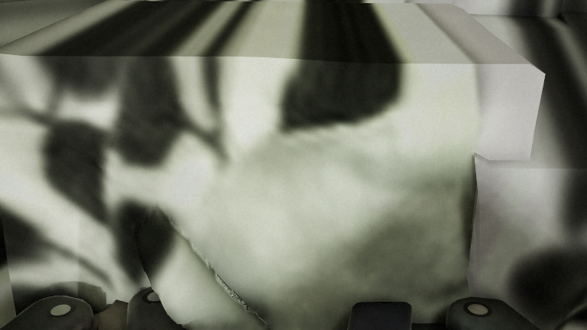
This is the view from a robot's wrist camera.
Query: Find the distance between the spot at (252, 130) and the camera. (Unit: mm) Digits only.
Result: 139
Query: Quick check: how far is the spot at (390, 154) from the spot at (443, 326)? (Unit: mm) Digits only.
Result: 39
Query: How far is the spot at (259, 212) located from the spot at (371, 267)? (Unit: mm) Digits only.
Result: 26
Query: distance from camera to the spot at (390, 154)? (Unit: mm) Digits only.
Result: 134
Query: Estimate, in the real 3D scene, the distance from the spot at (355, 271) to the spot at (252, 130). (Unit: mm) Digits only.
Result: 36
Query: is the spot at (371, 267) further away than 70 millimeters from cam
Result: yes
